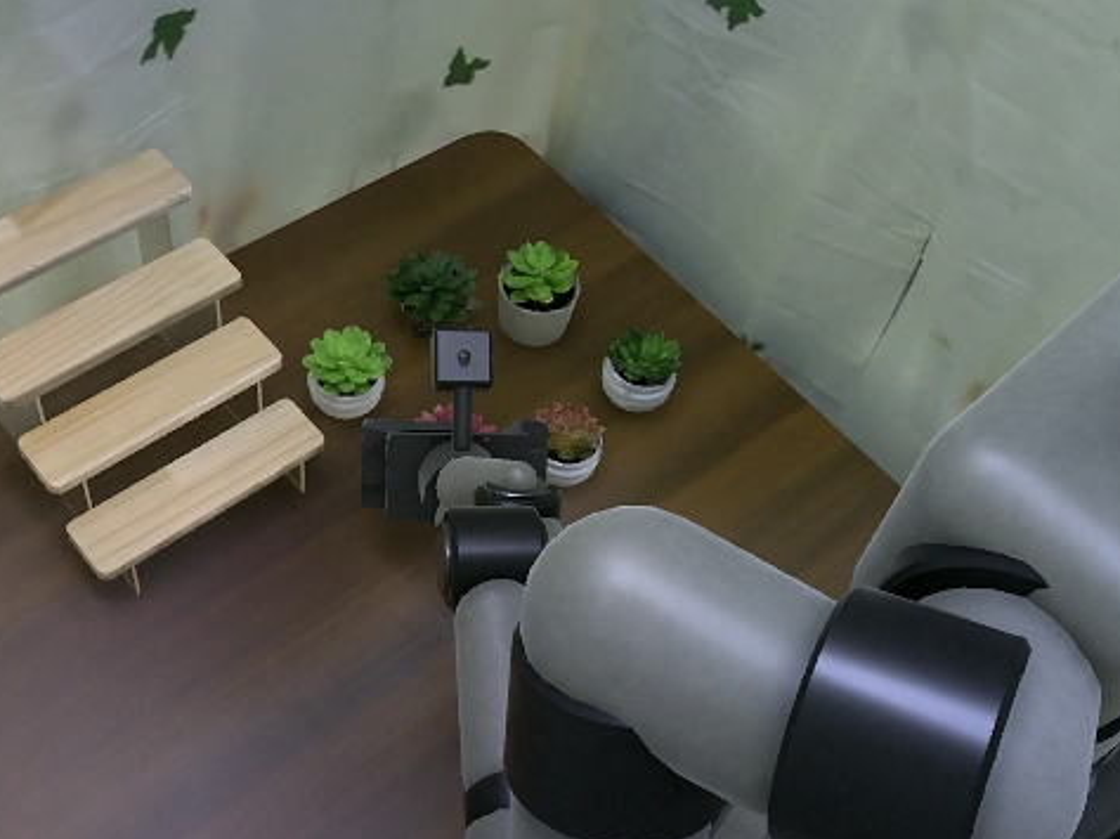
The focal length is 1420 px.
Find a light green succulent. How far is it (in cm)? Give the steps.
Position in the image: (353, 384)
Opposite edges: (328, 415), (358, 326)
Size in the image = √((358 - 328)² + (415 - 326)²) = 94 px
Real size ≈ 7.6 cm
Depth = focal length · real size / size in the image = 1420 · 7.6 / 94 = 114.8 cm
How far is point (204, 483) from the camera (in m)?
1.062
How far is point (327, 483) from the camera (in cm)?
113.6
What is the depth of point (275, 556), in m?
1.093
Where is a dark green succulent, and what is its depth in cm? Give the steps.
Position in the image: (417, 280)
Opposite edges: (390, 299), (477, 287)
Size in the image = √((477 - 390)² + (299 - 287)²) = 88 px
Real size ≈ 7.5 cm
Depth = focal length · real size / size in the image = 1420 · 7.5 / 88 = 121.0 cm
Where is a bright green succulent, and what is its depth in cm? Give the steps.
Position in the image: (544, 317)
Opposite edges: (538, 243), (538, 345)
Size in the image = 345 - 243 = 102 px
Real size ≈ 8.7 cm
Depth = focal length · real size / size in the image = 1420 · 8.7 / 102 = 121.1 cm
